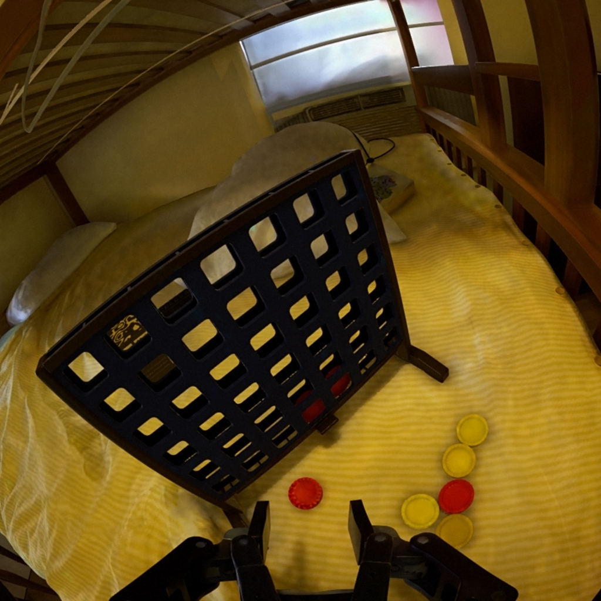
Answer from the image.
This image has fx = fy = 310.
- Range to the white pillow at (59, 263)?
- About 1182 mm.
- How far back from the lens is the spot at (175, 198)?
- About 1565 mm.
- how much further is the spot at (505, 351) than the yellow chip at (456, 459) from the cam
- About 53 mm.
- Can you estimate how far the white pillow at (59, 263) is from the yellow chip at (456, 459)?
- About 1675 mm.
